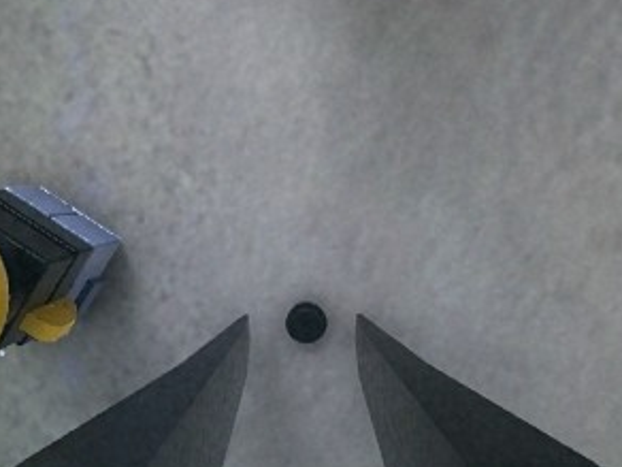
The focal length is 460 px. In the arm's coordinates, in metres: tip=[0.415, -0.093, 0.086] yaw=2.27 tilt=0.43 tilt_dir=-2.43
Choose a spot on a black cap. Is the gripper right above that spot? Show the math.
Black cap: pixel (309, 320)
Spot straight below the gripper: (302, 315)
Offset right in the image: about 0.002 m
Offset up in the image: about -0.002 m
Image right, in the arm's axes = (cos(yaw), sin(yaw)) = (cos(2.27), sin(2.27)) = (-0.644, 0.765)
Image up, in the arm's axes = (-sin(yaw), cos(yaw)) = (-0.765, -0.644)
Move = offset right * image right + offset up * image up = 0.002 * (-0.644, 0.765) + (-0.002) * (-0.765, -0.644) = (0.000, 0.003) m
Goal = tip + move = (0.415, -0.093) + (0.000, 0.003) = (0.415, -0.090) m
Distance to move = sqrt(0.000^2 + 0.003^2) = 0.003 m
Lined up (within 0.02 m)? 0.003 < 0.02, so yes
